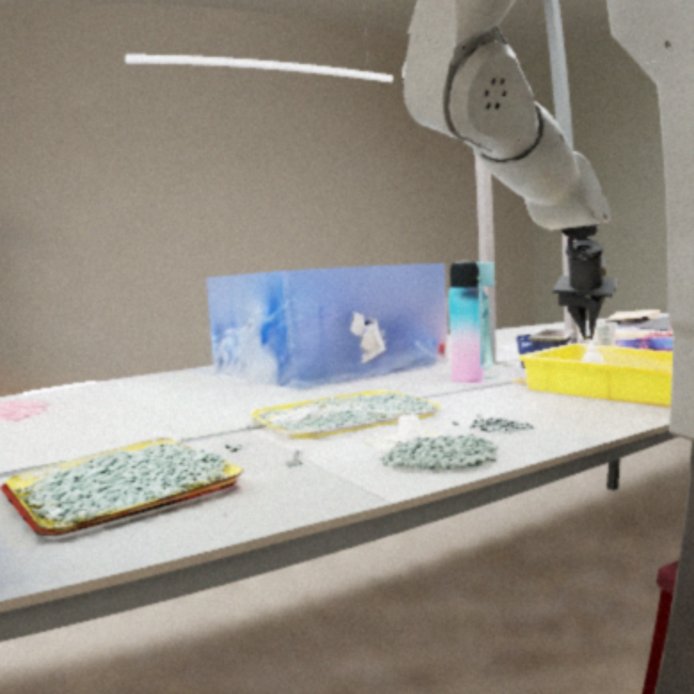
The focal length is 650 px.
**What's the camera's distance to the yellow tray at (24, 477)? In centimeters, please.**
That's 76 cm.

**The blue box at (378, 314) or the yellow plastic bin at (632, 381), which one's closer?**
The closer one is the yellow plastic bin.

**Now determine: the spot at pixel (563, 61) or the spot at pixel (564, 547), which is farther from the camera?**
The spot at pixel (564, 547) is farther.

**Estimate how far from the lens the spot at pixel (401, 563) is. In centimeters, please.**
211 cm, roughly.

